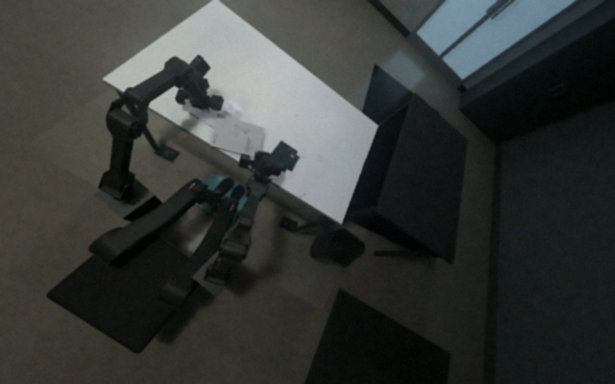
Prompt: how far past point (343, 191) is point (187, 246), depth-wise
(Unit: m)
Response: 0.26

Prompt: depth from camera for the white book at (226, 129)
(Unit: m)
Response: 0.94

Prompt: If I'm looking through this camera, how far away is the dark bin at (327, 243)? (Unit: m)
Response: 1.55

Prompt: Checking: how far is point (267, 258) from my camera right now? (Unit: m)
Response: 1.61

